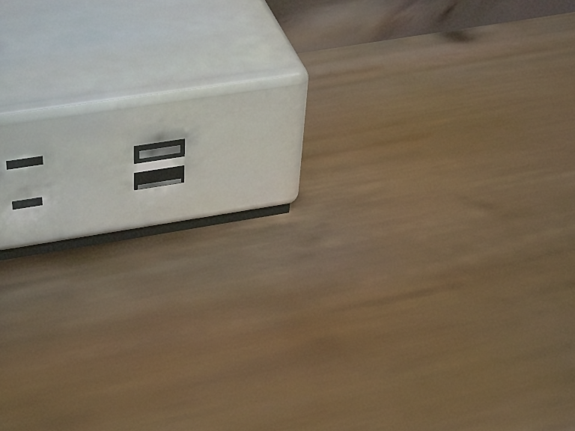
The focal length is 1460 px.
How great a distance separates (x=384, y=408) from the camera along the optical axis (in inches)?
13.73

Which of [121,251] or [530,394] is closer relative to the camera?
[530,394]

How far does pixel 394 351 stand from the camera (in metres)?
0.36

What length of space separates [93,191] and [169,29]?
0.05 metres

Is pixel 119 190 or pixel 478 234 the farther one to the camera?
pixel 478 234

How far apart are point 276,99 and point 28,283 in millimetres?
78

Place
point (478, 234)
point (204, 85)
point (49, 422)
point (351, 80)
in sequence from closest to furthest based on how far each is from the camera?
point (49, 422)
point (204, 85)
point (478, 234)
point (351, 80)

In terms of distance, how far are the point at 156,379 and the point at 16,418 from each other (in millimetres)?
34

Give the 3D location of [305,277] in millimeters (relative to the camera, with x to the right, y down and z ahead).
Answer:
(5, 16, 381)

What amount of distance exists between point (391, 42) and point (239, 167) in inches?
4.16

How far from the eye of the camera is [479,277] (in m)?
0.39

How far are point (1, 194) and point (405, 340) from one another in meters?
0.11

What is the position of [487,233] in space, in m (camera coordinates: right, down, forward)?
(0.054, 0.005, 0.399)

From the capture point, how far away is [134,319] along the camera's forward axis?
0.36 metres

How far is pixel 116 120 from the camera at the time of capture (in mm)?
359

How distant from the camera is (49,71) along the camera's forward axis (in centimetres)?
36.2

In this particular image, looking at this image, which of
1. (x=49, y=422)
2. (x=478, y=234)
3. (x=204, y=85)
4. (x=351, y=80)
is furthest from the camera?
(x=351, y=80)

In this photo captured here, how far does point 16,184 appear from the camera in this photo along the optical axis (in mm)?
362

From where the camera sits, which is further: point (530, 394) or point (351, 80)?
point (351, 80)

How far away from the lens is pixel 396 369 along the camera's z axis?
35.9cm

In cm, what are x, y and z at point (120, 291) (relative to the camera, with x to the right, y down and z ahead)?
(-4.2, 1.9, 37.3)

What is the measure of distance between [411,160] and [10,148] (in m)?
0.12

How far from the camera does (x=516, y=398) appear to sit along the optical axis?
1.162 ft
